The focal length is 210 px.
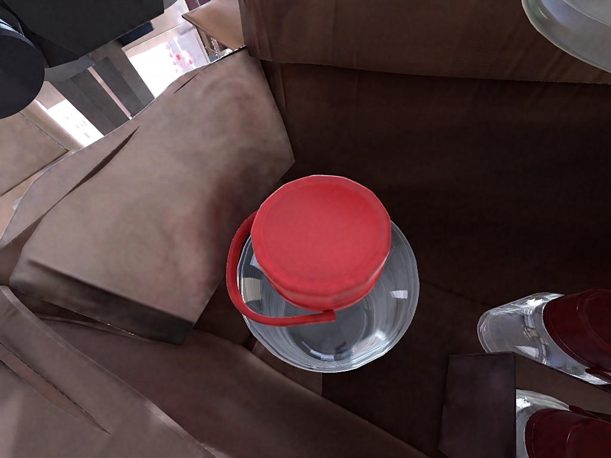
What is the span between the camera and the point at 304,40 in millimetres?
202

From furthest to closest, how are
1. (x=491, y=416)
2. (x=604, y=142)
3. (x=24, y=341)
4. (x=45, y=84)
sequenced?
(x=45, y=84)
(x=491, y=416)
(x=604, y=142)
(x=24, y=341)

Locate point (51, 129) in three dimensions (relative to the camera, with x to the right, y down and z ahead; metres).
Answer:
(-1.352, -0.531, 1.117)

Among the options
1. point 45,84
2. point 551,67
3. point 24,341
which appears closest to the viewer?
point 24,341

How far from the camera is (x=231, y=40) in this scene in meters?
0.347

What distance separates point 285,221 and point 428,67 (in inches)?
6.98

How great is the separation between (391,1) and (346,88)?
8.4 cm

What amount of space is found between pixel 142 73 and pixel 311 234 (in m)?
1.465

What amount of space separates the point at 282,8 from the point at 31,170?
1.635 m

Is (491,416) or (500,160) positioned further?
(491,416)

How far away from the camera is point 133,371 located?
119 mm

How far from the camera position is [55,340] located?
3.52 inches

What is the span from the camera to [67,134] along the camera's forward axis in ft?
3.443

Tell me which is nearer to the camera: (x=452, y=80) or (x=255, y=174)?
(x=452, y=80)

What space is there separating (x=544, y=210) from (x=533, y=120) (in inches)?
4.40

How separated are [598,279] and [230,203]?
19.18 inches

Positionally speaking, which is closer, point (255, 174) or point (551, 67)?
point (551, 67)

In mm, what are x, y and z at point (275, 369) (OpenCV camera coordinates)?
(-58, 272, 406)

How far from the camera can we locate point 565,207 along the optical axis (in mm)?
225

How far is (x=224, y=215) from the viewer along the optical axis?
0.239 metres

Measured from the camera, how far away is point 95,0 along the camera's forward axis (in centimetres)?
30.9

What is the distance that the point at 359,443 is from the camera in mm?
207

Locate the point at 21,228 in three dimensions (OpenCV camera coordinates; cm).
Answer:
(-16.6, 0.0, 12.3)
